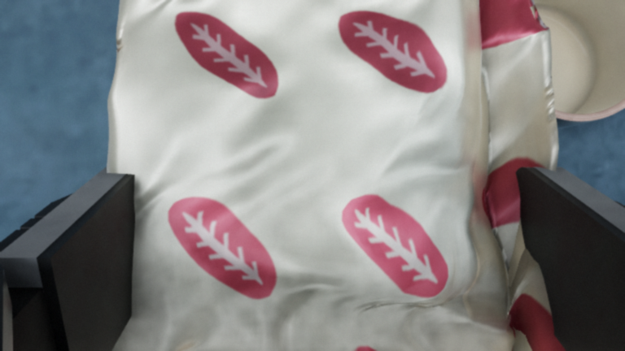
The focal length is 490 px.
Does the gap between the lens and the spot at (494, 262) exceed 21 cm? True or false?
False.
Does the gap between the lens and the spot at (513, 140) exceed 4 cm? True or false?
True.
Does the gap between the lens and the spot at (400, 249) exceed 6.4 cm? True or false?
True.
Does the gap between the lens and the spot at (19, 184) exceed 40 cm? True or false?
False.
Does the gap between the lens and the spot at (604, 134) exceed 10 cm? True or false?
True.
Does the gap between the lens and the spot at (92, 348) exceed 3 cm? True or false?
True.
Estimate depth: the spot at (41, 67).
The camera depth at the spot at (41, 67) is 20.5 cm.
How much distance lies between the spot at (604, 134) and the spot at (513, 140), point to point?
The distance of the spot at (604, 134) from the spot at (513, 140) is about 14.4 cm.
